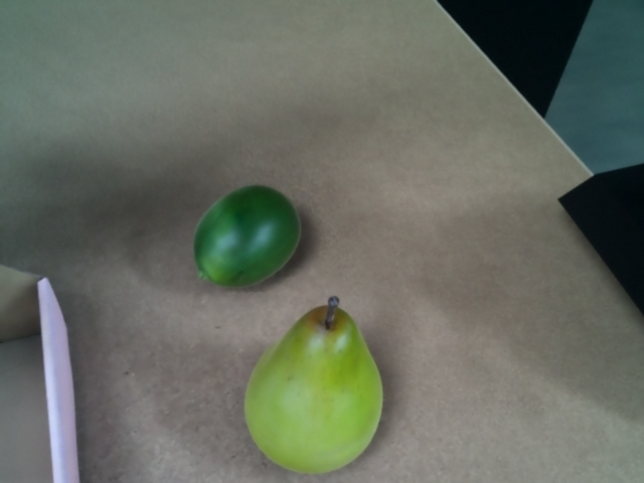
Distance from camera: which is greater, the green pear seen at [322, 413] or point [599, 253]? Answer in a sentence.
That would be point [599, 253].
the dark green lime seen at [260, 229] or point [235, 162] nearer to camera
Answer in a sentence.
It looks like the dark green lime seen at [260, 229] is nearer.
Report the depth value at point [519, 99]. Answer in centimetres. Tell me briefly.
Approximately 60.0 centimeters.
